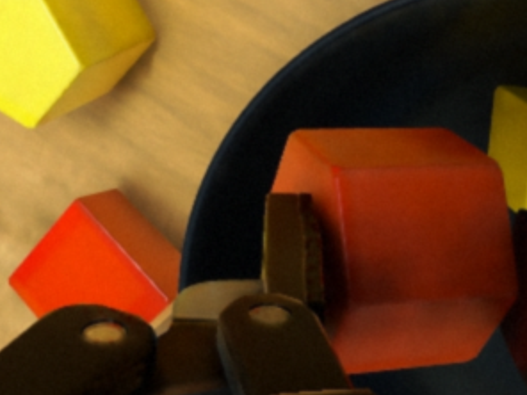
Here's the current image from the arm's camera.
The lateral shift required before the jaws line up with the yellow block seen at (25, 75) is 3 inches left.
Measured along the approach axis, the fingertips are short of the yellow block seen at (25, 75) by 5 inches.
